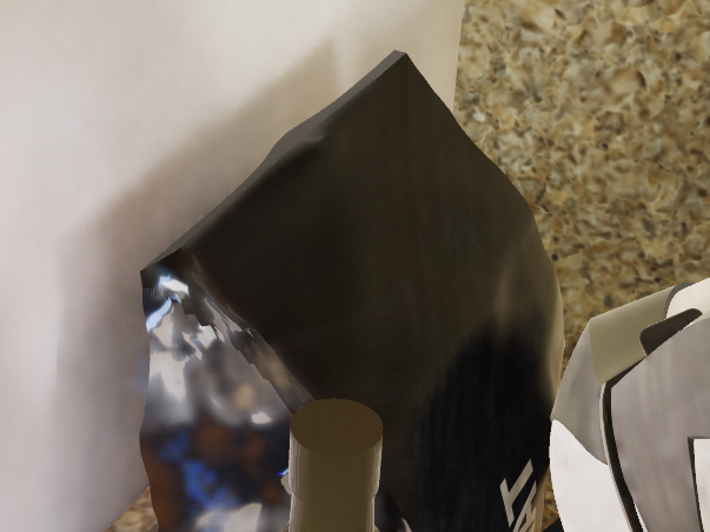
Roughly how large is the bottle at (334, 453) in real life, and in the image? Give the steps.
True size ~ 4.0 cm
Edges: (330, 511), (338, 399)
Apparent size = sqrt((338 - 330)**2 + (511 - 399)**2) = 112 px
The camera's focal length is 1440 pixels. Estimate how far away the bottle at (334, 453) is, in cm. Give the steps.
Distance from the camera = focal length * true size / apparent size = 1440 * 4.0 / 112 = 51.4 cm
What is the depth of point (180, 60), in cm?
66.3
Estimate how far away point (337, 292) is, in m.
0.649
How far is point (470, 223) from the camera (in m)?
0.731
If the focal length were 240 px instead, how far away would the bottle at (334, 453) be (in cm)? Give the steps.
Distance from the camera = focal length * true size / apparent size = 240 * 4.0 / 112 = 8.6 cm
